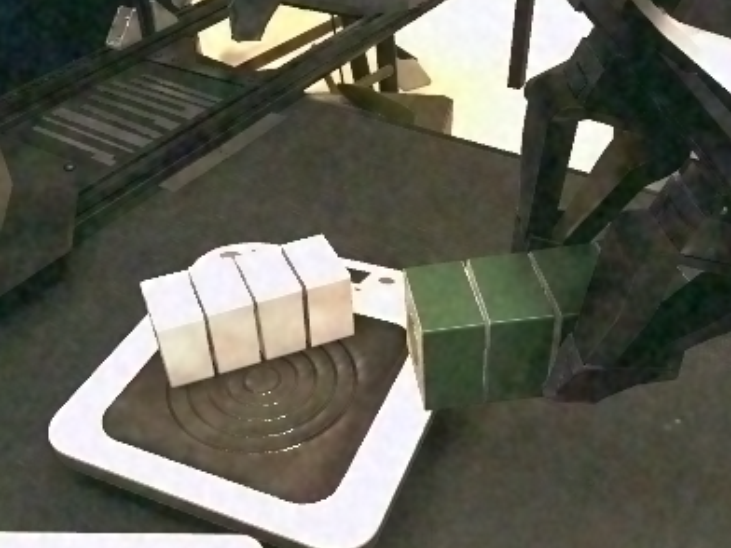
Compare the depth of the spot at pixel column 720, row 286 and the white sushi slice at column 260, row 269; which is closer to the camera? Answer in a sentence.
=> The nearer one is the spot at pixel column 720, row 286.
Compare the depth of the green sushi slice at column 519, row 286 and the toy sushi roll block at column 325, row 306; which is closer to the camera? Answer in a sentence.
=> The nearer one is the green sushi slice.
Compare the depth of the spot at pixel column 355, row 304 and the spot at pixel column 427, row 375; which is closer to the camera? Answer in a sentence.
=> The nearer one is the spot at pixel column 427, row 375.
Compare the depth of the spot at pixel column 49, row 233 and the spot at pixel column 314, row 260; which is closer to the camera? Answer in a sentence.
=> The nearer one is the spot at pixel column 314, row 260.
